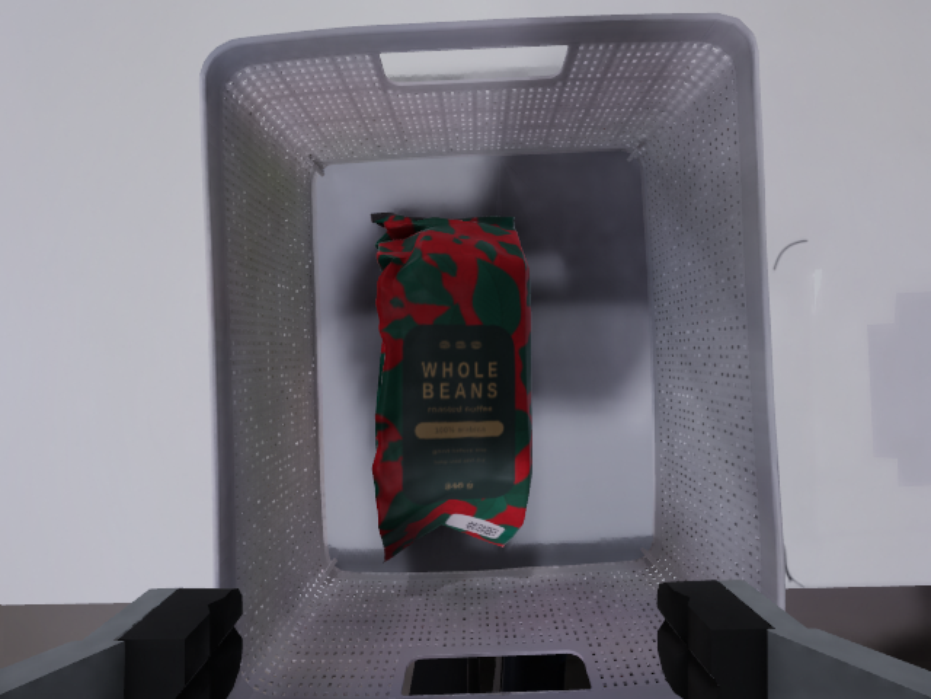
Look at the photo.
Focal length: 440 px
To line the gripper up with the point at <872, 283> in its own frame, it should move 0.323 m right and 0.105 m up.
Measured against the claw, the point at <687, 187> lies right.
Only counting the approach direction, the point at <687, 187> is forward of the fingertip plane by 0.193 m.
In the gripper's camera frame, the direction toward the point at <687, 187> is up.
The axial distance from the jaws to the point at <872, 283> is 0.249 m.
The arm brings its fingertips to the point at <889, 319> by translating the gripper 0.336 m right, 0.077 m up and 0.248 m forward.
